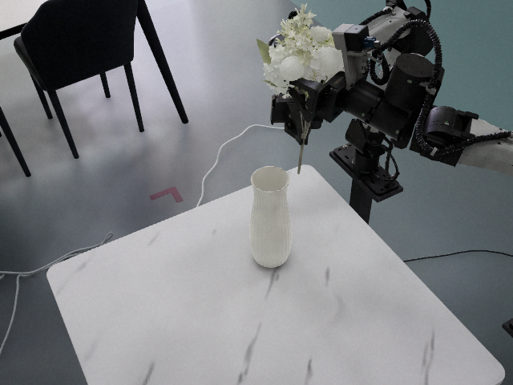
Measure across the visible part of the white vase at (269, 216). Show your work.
Physical size ≈ 8.6 cm
Endpoints: (250, 216), (290, 216)
Apparent size = 290 − 250 = 40 px
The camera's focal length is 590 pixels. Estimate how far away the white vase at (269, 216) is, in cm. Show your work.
Distance from the camera = focal length × physical size ÷ apparent size = 590 × 8.6 ÷ 40 = 126.8 cm
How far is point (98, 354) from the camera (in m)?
1.19
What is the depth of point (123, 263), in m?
1.35
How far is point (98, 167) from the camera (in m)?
2.69
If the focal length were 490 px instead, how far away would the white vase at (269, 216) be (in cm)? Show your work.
Distance from the camera = focal length × physical size ÷ apparent size = 490 × 8.6 ÷ 40 = 105.3 cm
